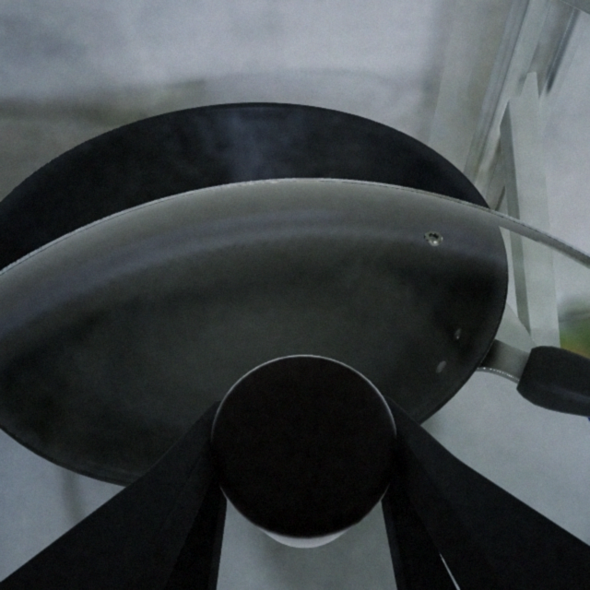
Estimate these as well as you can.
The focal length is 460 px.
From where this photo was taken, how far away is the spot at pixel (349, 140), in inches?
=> ~15.1in
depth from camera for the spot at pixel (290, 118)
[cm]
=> ~39.4cm
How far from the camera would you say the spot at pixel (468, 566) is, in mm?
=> ~59mm
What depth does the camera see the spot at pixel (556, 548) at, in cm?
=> ~5.6cm
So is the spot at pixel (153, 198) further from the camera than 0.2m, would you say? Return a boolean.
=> true
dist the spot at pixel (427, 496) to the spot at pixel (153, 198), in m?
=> ~0.367m
